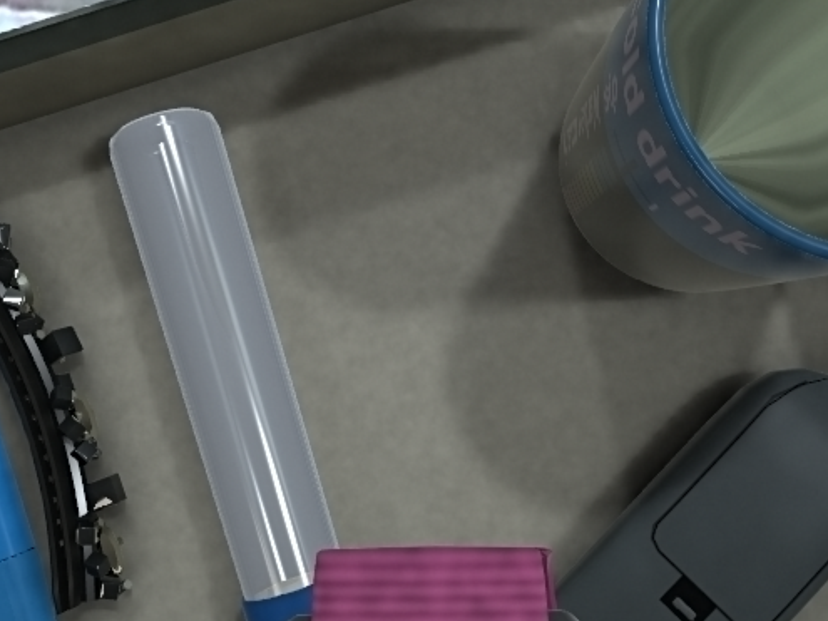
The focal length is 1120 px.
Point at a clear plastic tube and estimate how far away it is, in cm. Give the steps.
Position in the image: (266, 509)
Edge pixels: (155, 112), (298, 588)
Size in pixels = √((298 − 155)² + (588 − 112)²) = 497 px
True size ≈ 11.0 cm
Distance from the camera = focal length × true size ÷ size in pixels = 1120 × 11.0 ÷ 497 = 24.8 cm
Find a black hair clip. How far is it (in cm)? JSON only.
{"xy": [77, 574], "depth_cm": 25.6}
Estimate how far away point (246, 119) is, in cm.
27.8
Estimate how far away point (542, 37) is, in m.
0.28
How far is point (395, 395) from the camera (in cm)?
27.1
